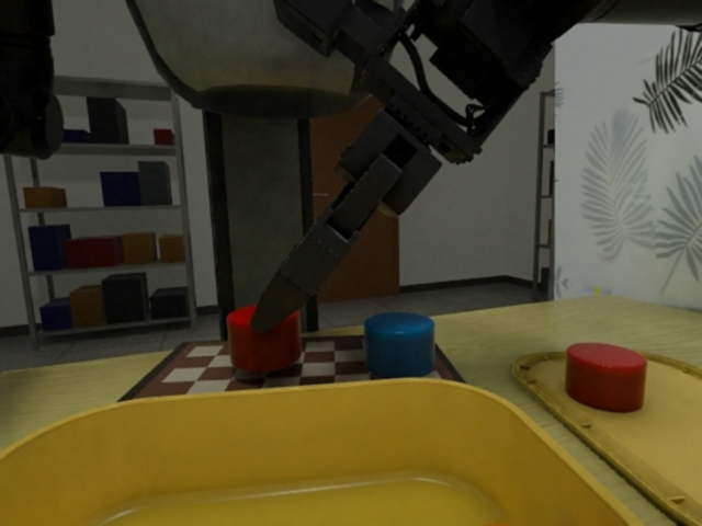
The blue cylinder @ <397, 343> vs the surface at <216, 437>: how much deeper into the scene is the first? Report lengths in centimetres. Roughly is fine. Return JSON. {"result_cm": 6}
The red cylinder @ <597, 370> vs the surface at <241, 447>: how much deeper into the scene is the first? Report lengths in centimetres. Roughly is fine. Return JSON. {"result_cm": 7}
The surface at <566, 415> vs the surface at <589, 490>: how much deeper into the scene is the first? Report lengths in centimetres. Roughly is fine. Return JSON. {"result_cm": 15}
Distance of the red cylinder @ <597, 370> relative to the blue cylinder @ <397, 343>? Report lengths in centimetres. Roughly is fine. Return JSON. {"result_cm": 15}
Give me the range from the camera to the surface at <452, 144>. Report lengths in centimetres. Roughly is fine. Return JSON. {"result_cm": 28}
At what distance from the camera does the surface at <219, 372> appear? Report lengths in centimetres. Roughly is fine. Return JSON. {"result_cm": 31}
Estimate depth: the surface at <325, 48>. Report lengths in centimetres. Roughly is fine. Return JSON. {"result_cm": 28}
